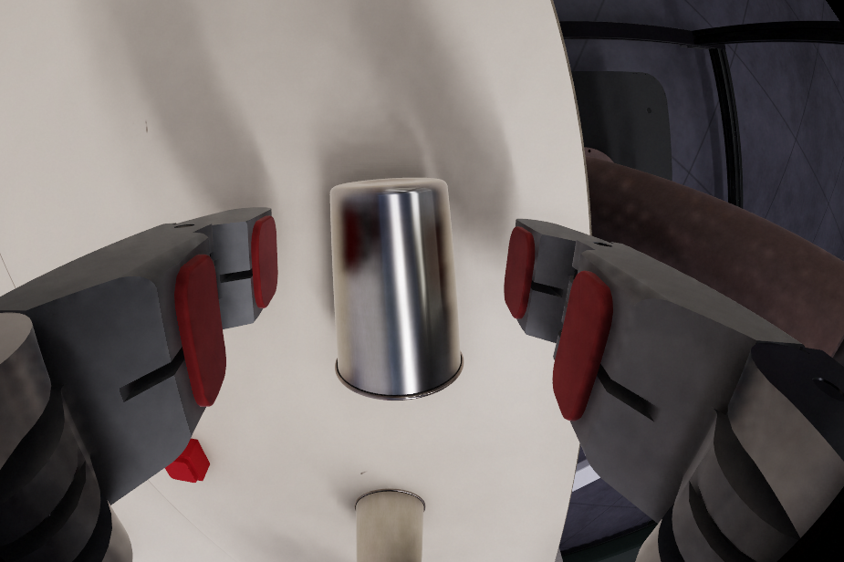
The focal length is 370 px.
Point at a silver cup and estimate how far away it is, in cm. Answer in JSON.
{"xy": [411, 328], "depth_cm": 13.8}
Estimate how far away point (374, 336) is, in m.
0.141
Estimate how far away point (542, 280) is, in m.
0.110
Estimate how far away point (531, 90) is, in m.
0.140
